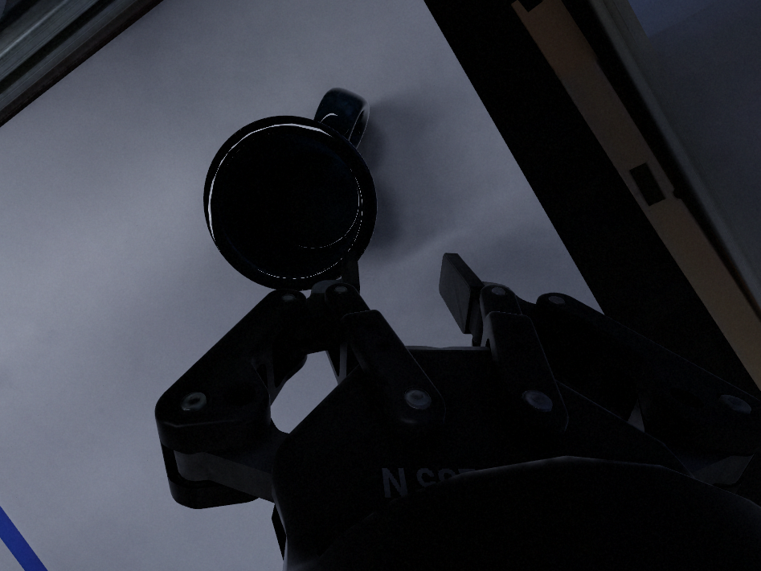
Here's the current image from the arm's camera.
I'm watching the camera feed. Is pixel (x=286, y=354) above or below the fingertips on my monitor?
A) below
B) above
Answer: A)
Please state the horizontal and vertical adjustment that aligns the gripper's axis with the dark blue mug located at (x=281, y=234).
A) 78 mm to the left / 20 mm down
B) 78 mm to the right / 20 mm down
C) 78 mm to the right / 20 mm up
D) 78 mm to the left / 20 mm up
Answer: A)
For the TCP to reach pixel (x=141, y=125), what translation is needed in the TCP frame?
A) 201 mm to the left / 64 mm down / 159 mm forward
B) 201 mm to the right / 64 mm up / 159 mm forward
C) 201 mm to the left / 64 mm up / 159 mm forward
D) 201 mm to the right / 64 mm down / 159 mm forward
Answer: C)
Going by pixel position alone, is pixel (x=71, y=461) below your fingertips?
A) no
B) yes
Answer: B)
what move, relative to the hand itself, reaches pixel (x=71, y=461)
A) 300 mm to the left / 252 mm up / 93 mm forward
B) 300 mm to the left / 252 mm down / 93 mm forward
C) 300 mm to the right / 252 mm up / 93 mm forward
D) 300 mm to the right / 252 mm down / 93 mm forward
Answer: B)
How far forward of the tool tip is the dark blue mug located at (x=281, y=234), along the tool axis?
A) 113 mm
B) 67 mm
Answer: A)
